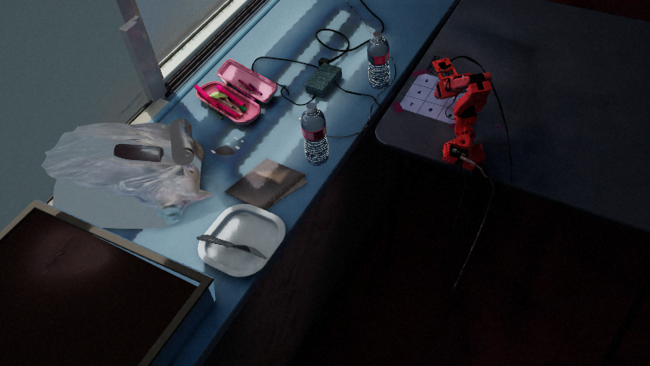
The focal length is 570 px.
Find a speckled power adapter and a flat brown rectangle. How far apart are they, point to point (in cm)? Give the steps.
Speckled power adapter: at (324, 79), depth: about 177.5 cm
Flat brown rectangle: at (280, 180), depth: about 155.5 cm
Difference across the image: about 33.9 cm
Depth difference = 177.5 - 155.5 = 22.0 cm
Total distance = sqrt(difference across the image^2 + depth difference^2) = sqrt(33.9^2 + 22.0^2) = 40.4 cm
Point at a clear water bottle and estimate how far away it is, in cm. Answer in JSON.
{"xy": [314, 126], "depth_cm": 146.7}
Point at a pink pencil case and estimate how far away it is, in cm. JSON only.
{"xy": [257, 91], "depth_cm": 177.7}
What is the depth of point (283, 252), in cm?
147.7
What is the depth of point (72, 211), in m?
1.488
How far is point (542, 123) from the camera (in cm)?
157.7
